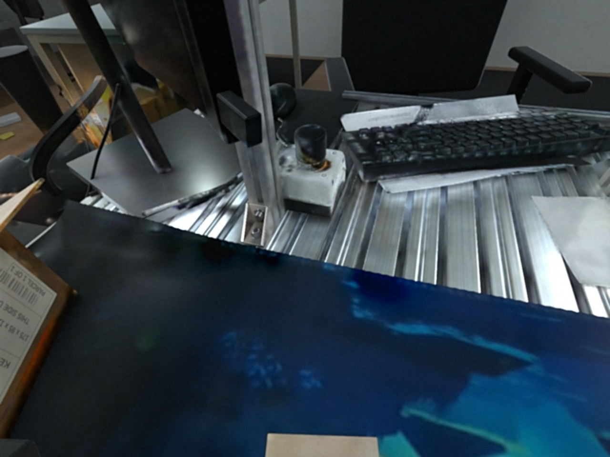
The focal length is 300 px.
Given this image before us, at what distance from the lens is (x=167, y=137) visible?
1.609ft

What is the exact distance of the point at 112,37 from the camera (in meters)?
1.060

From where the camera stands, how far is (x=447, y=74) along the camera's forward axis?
1049 mm

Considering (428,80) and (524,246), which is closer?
(524,246)

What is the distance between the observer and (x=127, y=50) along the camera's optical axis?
1493 millimetres

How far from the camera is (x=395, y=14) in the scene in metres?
0.924

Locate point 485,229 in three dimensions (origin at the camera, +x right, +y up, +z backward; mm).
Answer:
(202, -1, -341)

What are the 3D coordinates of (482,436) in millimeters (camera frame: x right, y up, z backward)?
(121, -142, -207)

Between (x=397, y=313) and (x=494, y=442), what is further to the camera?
(x=397, y=313)

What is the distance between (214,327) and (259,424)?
90 mm

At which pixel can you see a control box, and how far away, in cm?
[311,183], 33.7 cm

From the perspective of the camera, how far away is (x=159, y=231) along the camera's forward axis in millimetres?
341

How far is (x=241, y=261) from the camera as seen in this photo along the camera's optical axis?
0.319 m

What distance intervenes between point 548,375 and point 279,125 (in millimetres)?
474

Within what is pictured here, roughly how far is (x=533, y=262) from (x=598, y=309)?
6.1 centimetres

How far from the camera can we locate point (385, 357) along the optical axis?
24.7cm

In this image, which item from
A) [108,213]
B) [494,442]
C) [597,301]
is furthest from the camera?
[108,213]

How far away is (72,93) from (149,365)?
1.516 meters

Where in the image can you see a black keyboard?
[432,137]
